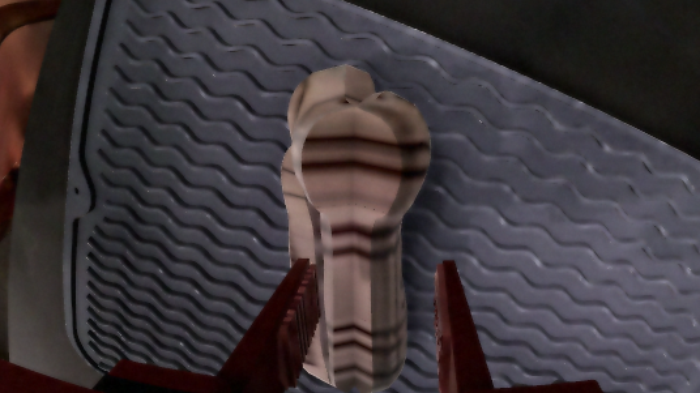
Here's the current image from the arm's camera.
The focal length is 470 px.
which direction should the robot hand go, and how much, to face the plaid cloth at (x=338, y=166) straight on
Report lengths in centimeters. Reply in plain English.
1.3 cm left and 3.9 cm up, roughly.
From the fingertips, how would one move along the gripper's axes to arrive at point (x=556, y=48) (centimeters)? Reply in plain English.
7.2 cm right, 8.1 cm up and 4.9 cm forward from the fingertips.
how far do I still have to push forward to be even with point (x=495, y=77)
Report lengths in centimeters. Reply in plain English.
Approx. 5.1 cm.
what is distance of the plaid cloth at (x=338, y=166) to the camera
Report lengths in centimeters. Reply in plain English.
I'd say 16.3 cm.
